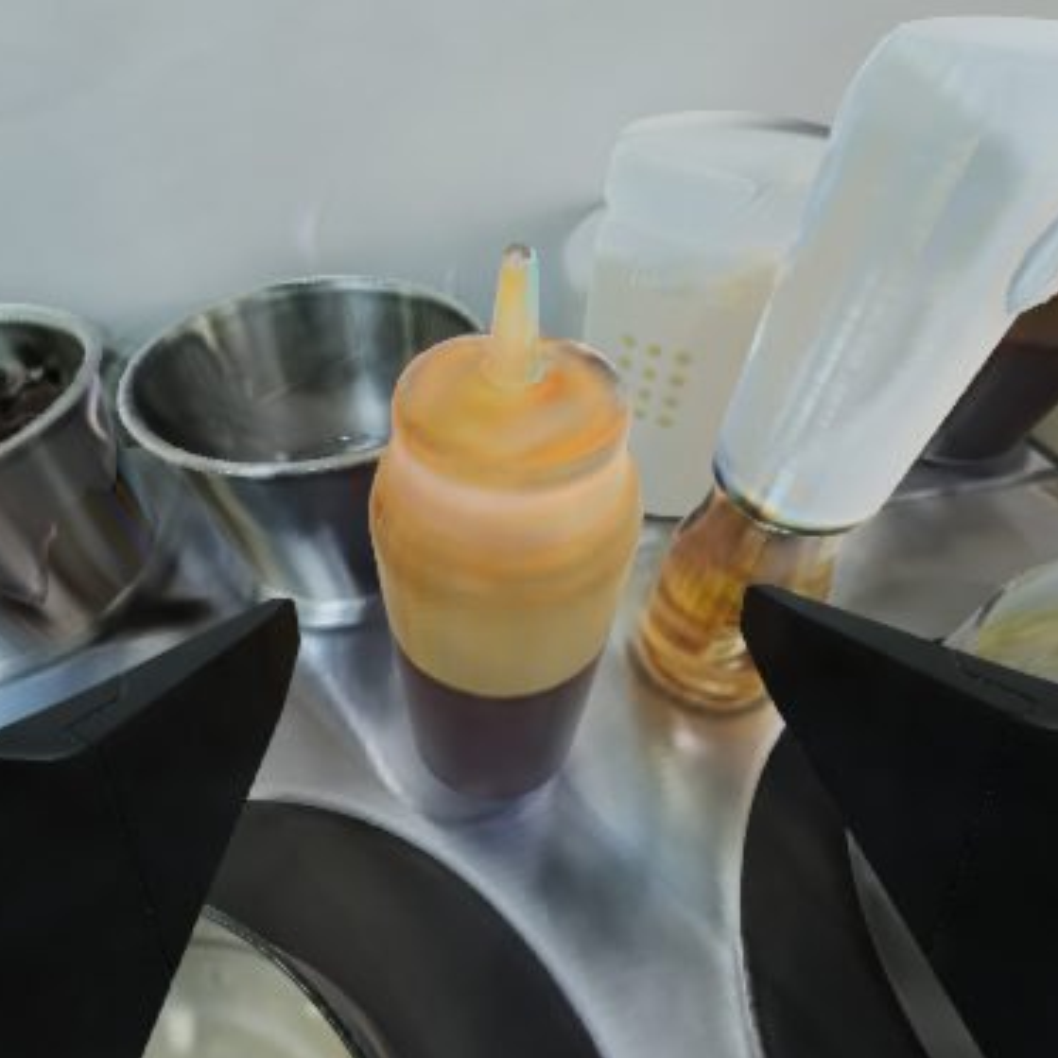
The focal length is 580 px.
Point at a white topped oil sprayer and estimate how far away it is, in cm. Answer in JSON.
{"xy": [792, 480], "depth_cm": 16.1}
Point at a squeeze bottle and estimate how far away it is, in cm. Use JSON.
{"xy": [463, 653], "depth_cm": 14.0}
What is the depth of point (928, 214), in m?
0.110
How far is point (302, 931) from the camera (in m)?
0.195
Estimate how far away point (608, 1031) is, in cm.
17.9
